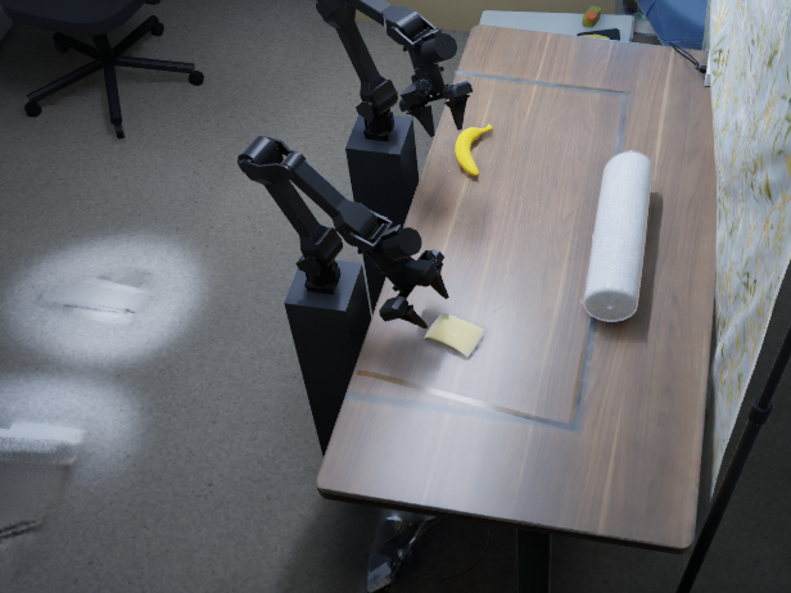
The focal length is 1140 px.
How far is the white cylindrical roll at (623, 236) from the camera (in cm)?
258.1
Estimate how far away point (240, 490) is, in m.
3.17
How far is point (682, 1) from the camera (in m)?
4.09
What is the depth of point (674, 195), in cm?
274.9
